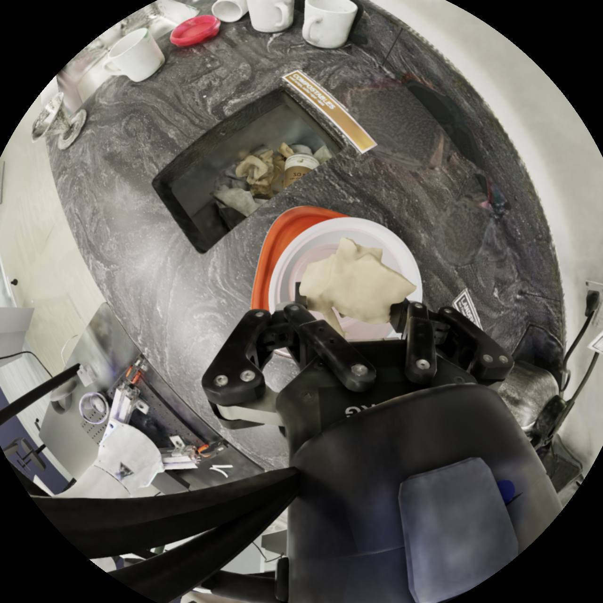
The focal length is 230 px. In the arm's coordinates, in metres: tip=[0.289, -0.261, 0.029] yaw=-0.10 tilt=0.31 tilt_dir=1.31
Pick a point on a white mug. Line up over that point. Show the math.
White mug: pixel (329, 42)
Spot straight below the gripper: (330, 283)
Error right in the image ≈ 0.020 m
Error up in the image ≈ 0.403 m
Image right, in the arm's axes = (cos(yaw), sin(yaw)) = (cos(-0.10), sin(-0.10)) = (0.995, -0.100)
Image up, in the arm's axes = (-sin(yaw), cos(yaw)) = (0.100, 0.995)
Move = error right · image right + error up · image up = 0.020 · (0.995, -0.100) + 0.403 · (0.100, 0.995) = (0.060, 0.399) m
New position = tip + move = (0.289, -0.261) + (0.060, 0.399) = (0.349, 0.138) m
Distance to move = √(0.060² + 0.399²) = 0.403 m
Lined up already (within 0.02 m)? 0.403 ≥ 0.02, so no
